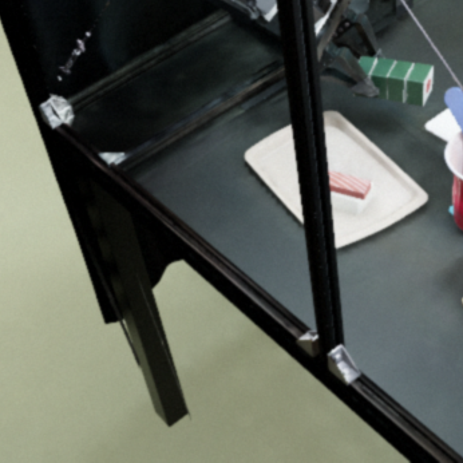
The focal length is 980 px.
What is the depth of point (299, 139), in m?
0.837
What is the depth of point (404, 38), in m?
1.449
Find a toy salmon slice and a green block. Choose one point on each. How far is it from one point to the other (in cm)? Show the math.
Toy salmon slice: at (363, 189), depth ≈ 119.5 cm
Green block: at (395, 82), depth ≈ 119.8 cm
Offset in the image plane ≈ 13.6 cm
Depth offset = 119.8 - 119.5 = 0.3 cm
Straight-line distance = √(offset in the image plane² + depth offset²) = √(13.6² + 0.3²) = 13.6 cm
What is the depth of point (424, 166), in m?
1.256
